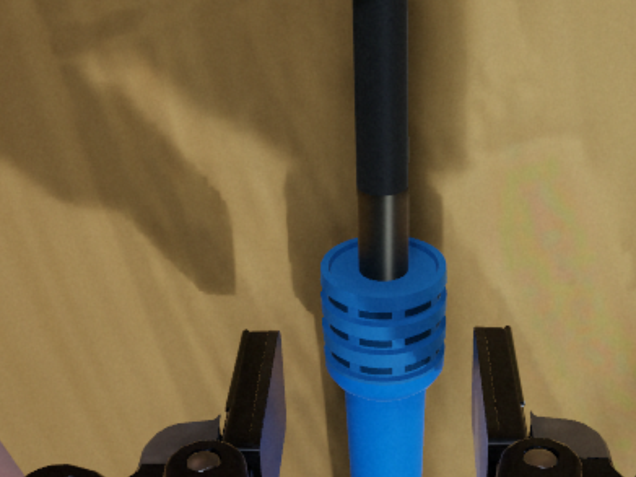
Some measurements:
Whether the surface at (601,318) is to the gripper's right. yes
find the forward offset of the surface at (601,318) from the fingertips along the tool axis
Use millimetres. 22 mm ahead.
